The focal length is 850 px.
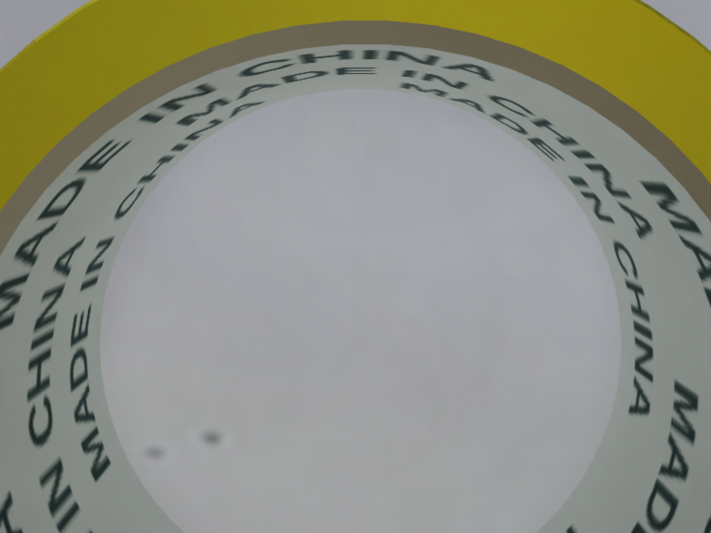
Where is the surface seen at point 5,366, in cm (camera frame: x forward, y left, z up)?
(8.8, 3.6, -1.0)

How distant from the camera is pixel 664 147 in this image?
7.4cm

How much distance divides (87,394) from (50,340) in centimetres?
1.8

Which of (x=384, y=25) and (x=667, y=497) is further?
(x=667, y=497)

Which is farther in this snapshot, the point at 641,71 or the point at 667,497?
the point at 667,497

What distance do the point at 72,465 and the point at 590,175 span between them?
0.242 feet

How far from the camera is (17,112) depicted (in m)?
0.074

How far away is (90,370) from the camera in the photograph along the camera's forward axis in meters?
0.119

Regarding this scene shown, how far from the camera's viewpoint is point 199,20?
73mm

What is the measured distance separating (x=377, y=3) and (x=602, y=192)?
1.74 inches

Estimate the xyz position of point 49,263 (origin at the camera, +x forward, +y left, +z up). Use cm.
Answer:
(9.2, 3.3, 0.0)

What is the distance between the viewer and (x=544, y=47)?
0.073 meters

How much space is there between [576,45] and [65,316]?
69mm

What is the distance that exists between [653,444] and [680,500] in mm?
12

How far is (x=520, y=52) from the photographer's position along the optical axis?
7.3 cm

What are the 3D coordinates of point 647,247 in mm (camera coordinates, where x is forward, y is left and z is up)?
(100, -34, 2)

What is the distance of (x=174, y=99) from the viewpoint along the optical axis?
0.078 metres

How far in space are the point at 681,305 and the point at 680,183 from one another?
2.6 cm

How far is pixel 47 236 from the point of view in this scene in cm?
8.6

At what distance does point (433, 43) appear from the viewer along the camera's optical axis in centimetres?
7.3
